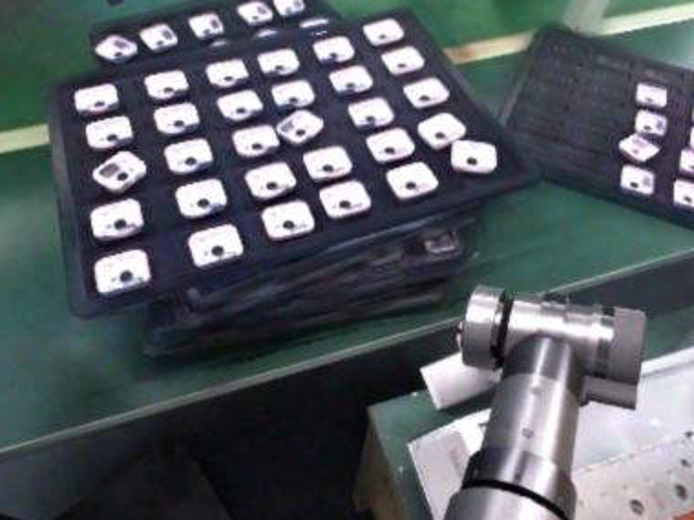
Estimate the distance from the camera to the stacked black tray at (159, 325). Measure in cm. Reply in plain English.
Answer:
The range from the camera to the stacked black tray at (159, 325) is 46.7 centimeters.
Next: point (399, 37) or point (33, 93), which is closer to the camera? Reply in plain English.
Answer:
Of point (399, 37) and point (33, 93), nearest the camera position is point (399, 37).
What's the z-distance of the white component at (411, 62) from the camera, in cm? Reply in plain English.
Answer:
Seen from the camera, the white component at (411, 62) lies at a depth of 61.9 centimeters.
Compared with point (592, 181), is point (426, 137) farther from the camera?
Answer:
No.
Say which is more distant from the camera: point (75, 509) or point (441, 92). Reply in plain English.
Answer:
From the camera's viewpoint, the farther of point (75, 509) and point (441, 92) is point (75, 509).
